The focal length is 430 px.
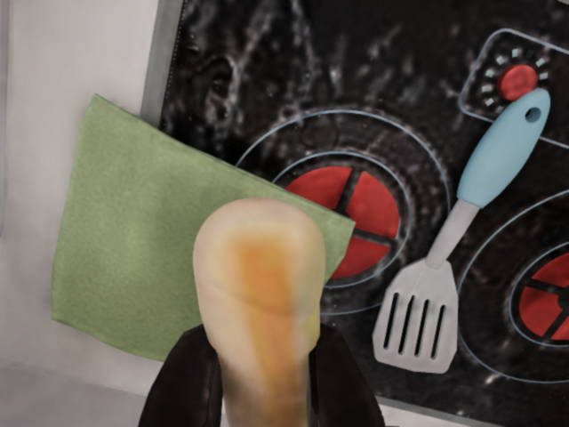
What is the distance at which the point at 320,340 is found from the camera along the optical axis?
13.0 centimetres

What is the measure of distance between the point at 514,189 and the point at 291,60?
0.325 feet

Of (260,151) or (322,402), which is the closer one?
(322,402)

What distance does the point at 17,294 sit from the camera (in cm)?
19.6

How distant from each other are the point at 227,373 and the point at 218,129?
8.4 cm

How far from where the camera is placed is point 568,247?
17.8 centimetres

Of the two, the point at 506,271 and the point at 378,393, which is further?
the point at 378,393

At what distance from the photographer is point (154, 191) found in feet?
0.528

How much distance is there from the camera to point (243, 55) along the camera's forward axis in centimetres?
14.6

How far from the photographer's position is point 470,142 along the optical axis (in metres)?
0.158

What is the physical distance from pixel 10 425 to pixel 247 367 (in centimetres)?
14.0

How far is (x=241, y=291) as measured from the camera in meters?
0.111

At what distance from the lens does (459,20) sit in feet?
0.460

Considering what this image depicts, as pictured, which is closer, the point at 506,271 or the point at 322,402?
the point at 322,402

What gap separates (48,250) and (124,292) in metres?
0.039

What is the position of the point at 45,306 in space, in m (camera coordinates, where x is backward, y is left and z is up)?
(-0.199, 0.111, -0.043)

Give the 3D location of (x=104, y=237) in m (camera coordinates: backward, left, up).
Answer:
(-0.172, 0.072, -0.009)

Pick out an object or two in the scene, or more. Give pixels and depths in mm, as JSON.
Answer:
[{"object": "grey spatula", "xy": [500, 156], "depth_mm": 152}, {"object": "bread", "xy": [239, 247], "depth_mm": 107}]
